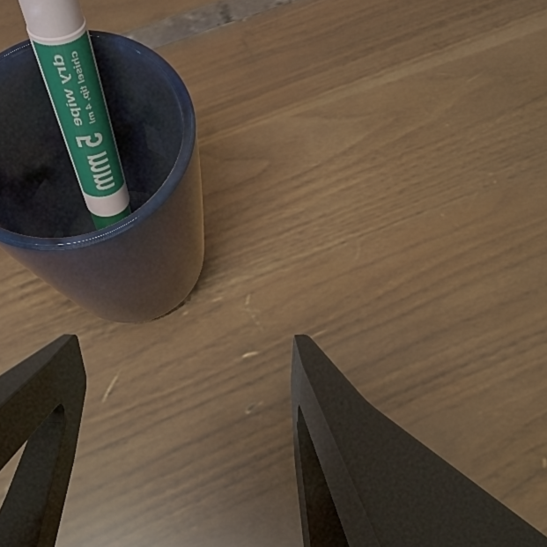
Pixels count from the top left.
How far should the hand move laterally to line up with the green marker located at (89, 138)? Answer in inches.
left by 1.7 inches
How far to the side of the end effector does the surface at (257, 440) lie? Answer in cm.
right by 1.8 centimeters
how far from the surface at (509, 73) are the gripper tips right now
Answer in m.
approximately 0.274 meters
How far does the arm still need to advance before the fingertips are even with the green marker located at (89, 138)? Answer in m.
approximately 0.104 meters
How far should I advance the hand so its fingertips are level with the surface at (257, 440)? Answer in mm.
approximately 70 millimeters
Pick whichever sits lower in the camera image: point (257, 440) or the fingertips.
point (257, 440)
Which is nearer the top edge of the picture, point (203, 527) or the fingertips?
the fingertips
